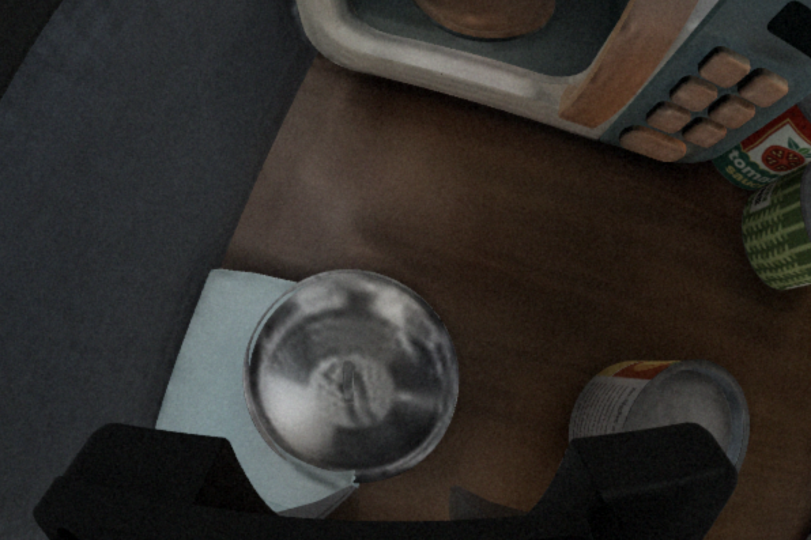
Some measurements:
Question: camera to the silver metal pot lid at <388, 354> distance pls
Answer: Around 191 mm

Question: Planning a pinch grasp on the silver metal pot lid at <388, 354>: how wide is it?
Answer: Around 94 mm

